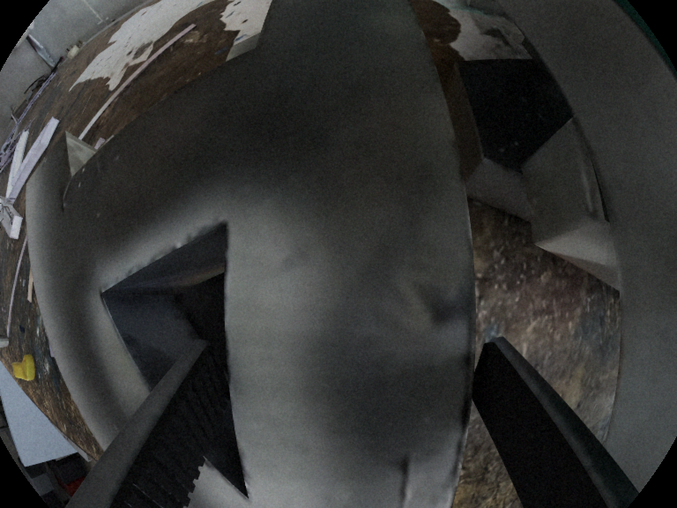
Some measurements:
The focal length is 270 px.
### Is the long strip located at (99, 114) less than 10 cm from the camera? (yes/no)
No.

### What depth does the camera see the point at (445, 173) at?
7.1 cm.

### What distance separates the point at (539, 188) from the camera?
10.4 cm.

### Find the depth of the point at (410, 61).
7.9 cm.

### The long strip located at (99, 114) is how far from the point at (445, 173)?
44.4 cm.

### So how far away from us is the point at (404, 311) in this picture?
6.7 cm.

